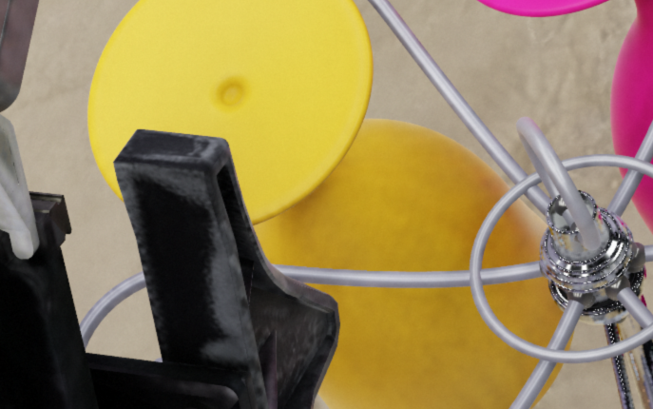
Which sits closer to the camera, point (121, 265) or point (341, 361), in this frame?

Point (341, 361).

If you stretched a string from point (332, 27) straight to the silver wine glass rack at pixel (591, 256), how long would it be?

Roughly 9.0 centimeters.

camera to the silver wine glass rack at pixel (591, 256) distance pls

Roughly 74.7 centimeters.

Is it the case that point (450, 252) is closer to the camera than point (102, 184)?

Yes.

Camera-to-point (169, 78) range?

Roughly 79.6 centimeters.

